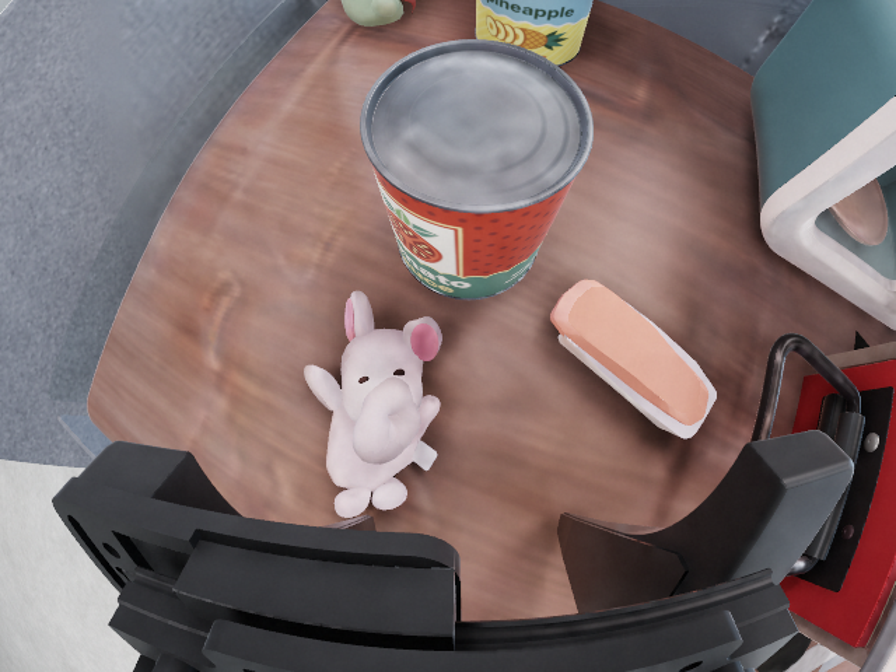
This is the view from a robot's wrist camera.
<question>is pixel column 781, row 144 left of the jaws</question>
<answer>No</answer>
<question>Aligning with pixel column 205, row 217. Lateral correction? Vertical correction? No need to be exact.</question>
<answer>Left by 14 cm / up by 11 cm</answer>
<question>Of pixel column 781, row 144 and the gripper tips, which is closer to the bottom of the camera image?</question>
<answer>The gripper tips</answer>
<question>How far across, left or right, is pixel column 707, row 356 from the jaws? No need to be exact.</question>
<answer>Right by 11 cm</answer>
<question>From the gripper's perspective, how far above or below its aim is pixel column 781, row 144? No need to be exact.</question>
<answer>Up by 16 cm</answer>
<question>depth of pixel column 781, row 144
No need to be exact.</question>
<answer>13 cm</answer>
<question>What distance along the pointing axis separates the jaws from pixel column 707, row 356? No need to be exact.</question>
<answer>4 cm</answer>
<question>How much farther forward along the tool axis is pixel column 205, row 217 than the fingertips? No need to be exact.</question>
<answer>8 cm</answer>
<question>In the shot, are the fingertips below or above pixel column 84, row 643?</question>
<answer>Above</answer>
